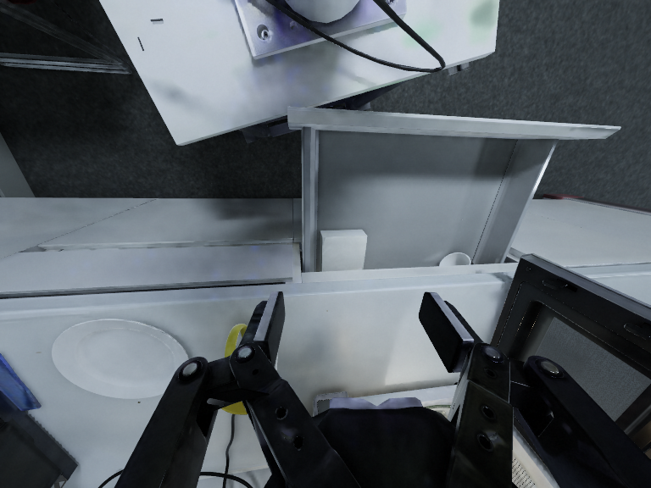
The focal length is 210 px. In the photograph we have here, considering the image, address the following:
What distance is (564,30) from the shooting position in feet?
3.35

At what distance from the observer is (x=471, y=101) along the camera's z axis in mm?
1098

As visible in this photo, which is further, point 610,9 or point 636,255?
point 610,9

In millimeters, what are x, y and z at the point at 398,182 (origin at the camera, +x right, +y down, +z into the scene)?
(176, -147, 504)

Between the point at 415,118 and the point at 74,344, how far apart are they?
631mm

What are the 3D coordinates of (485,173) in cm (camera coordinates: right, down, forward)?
(39.9, -17.7, 52.5)

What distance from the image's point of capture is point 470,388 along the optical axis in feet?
0.22

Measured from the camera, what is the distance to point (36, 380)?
1.169 feet

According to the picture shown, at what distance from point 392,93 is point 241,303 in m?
1.18

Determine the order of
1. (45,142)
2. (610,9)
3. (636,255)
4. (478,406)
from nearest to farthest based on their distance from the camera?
(478,406) → (636,255) → (45,142) → (610,9)

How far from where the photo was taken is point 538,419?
8.2 cm

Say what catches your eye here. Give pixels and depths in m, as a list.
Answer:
- cabinet door (227, 215): 0.757 m
- drawer (370, 158): 0.472 m
- white plate (118, 356): 0.352 m
- blue mat (10, 379): 0.341 m

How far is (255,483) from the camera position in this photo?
0.56 m

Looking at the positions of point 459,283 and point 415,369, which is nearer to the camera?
point 459,283

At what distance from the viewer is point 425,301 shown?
125 mm

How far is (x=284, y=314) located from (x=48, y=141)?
1.52m

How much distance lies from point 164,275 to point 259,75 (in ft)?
1.30

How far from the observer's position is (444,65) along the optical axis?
31.1cm
